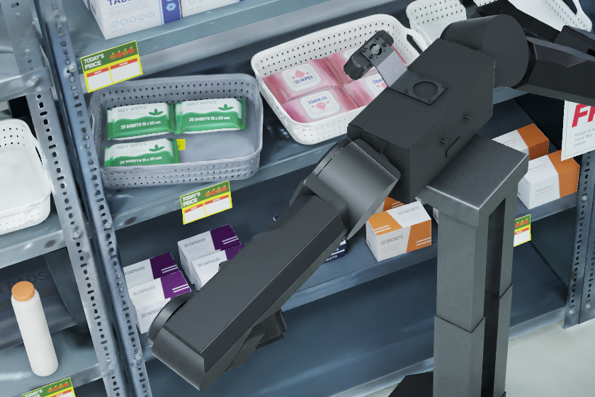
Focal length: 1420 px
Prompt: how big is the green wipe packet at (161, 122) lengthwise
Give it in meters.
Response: 0.14 m

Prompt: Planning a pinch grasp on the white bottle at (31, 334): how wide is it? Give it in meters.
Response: 0.05 m

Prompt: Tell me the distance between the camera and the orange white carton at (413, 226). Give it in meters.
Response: 3.11 m

